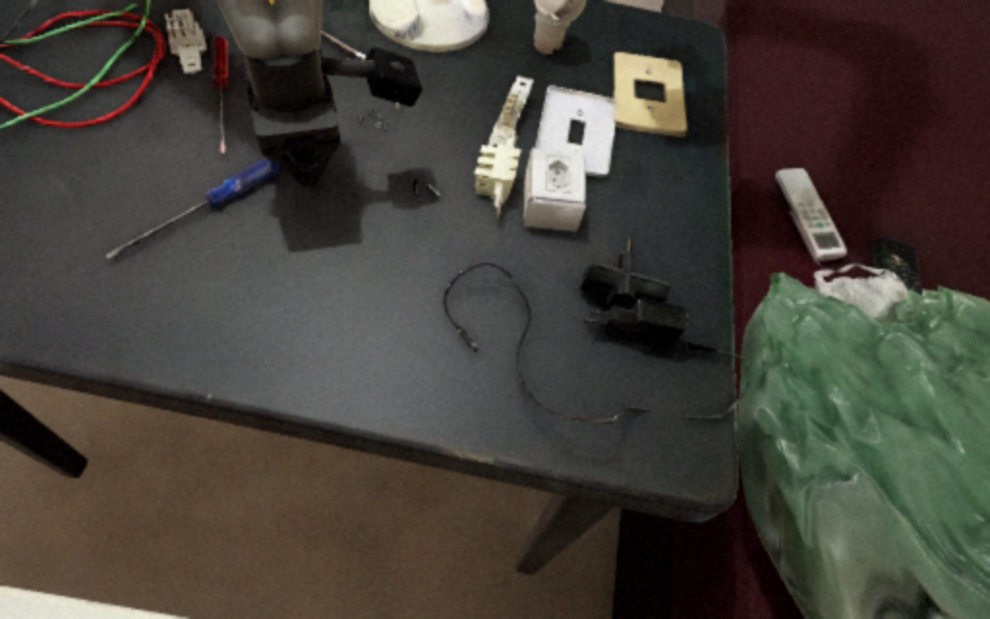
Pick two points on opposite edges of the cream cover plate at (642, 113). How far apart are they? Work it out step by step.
Real span ≈ 8.3 cm
Edges: (614, 94), (684, 94)
Span in the image = 684 − 614 = 70 px
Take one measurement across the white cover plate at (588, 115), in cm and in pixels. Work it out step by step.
Real span ≈ 8.1 cm
Edges: (539, 123), (612, 139)
Span in the image = √((612 − 539)² + (139 − 123)²) = 75 px
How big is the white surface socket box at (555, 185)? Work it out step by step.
Real span ≈ 7.5 cm
Edges: (551, 228), (559, 151)
Span in the image = √((559 − 551)² + (228 − 151)²) = 77 px
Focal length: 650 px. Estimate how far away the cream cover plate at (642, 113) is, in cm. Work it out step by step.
Distance from the camera = focal length × real span ÷ span in the image = 650 × 8.3 ÷ 70 = 77.1 cm
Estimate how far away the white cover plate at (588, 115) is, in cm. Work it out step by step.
Distance from the camera = focal length × real span ÷ span in the image = 650 × 8.1 ÷ 75 = 70.2 cm
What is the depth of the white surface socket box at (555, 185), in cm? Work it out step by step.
Distance from the camera = focal length × real span ÷ span in the image = 650 × 7.5 ÷ 77 = 63.3 cm
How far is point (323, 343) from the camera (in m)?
0.544
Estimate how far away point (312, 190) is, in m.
0.626
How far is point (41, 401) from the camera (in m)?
1.214
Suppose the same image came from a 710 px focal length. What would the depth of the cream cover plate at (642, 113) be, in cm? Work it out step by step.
Distance from the camera = focal length × real span ÷ span in the image = 710 × 8.3 ÷ 70 = 84.2 cm
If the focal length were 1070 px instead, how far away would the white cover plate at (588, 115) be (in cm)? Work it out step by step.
Distance from the camera = focal length × real span ÷ span in the image = 1070 × 8.1 ÷ 75 = 115.6 cm
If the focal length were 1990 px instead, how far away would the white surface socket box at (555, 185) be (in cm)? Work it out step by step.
Distance from the camera = focal length × real span ÷ span in the image = 1990 × 7.5 ÷ 77 = 193.8 cm
